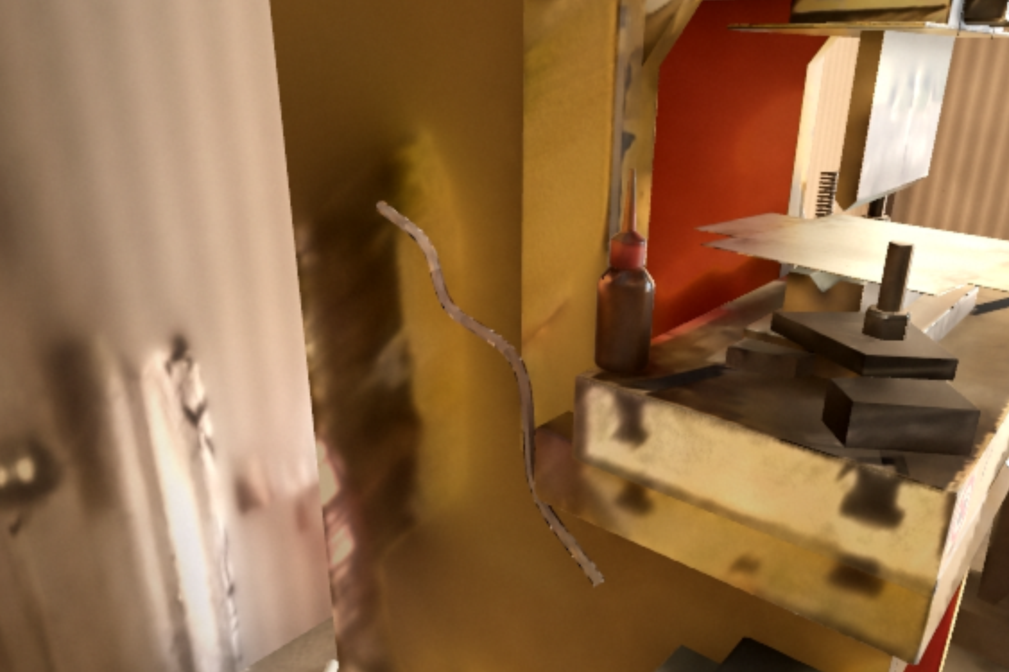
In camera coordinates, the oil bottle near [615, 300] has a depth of 54 centimeters.
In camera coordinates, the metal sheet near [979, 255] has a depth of 60 centimeters.
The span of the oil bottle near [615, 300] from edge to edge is 4 centimeters.
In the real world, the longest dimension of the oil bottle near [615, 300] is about 7 centimeters.
